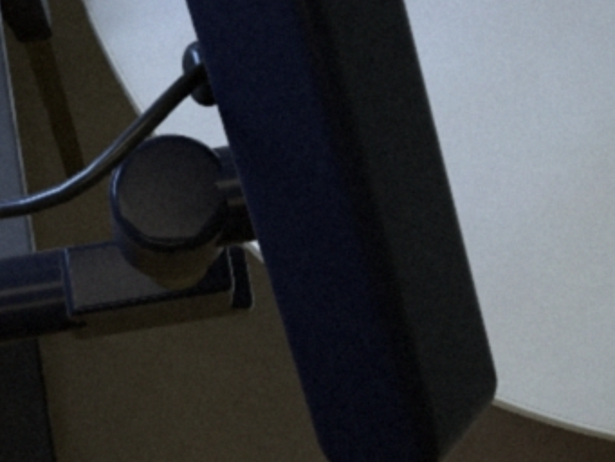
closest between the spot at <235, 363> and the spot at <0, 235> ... The spot at <0, 235>
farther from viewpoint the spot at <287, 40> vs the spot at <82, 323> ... The spot at <82, 323>
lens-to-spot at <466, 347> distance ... 0.320 m
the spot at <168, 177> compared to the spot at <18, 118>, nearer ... The spot at <168, 177>
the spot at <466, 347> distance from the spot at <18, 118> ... 1.418 m
